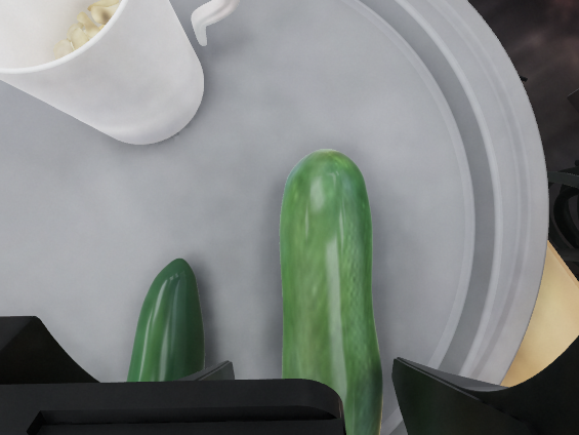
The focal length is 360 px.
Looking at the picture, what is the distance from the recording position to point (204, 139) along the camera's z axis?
0.195 meters

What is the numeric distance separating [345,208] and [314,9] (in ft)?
0.403

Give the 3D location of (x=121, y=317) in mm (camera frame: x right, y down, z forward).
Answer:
(-85, 50, 187)

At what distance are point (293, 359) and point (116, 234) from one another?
0.372 ft

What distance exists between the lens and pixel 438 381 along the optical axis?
10.1cm

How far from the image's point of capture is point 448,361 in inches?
6.70

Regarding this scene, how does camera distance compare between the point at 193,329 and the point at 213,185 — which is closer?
the point at 193,329

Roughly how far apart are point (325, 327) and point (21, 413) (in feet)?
0.374

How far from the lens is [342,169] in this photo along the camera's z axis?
0.493 ft

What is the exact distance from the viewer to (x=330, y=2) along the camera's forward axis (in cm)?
19.8

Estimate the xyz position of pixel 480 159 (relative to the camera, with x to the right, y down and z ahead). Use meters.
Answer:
(0.095, -0.029, 0.177)

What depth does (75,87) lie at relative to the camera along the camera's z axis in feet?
0.418

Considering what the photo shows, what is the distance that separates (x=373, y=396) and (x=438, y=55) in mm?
164

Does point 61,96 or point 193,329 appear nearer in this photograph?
point 61,96

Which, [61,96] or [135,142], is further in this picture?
[135,142]

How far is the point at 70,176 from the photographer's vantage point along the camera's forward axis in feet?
0.648

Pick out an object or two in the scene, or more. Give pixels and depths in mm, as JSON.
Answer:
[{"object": "large green zucchini", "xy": [321, 210], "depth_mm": 145}, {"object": "black cable", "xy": [569, 193], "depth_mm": 277}]

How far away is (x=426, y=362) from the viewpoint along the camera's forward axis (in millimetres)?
173
